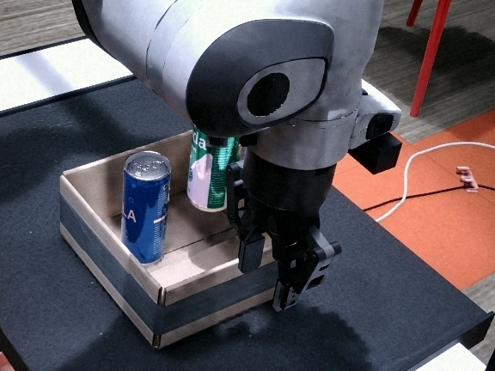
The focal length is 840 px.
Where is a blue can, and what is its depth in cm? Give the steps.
Location: (149, 165)
Edge pixels: (122, 207), (168, 209)
Apparent size = √((168 − 122)² + (209 − 207)²) = 46 px
Real size ≈ 5.2 cm
Distance from the camera = focal length × real size ÷ apparent size = 840 × 5.2 ÷ 46 = 95.0 cm
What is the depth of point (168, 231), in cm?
103.8
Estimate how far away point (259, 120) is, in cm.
54.2
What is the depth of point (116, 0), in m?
0.56
